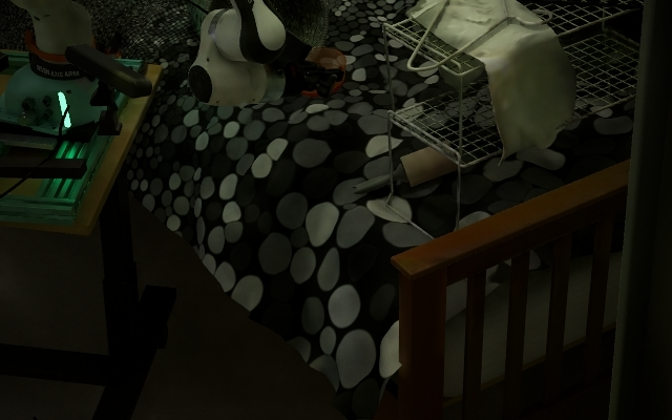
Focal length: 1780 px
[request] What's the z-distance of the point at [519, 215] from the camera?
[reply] Somewhere near 3.17 m.
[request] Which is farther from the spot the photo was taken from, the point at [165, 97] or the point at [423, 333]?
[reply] It's the point at [165, 97].
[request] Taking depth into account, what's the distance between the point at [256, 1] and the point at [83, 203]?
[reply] Roughly 0.56 m.
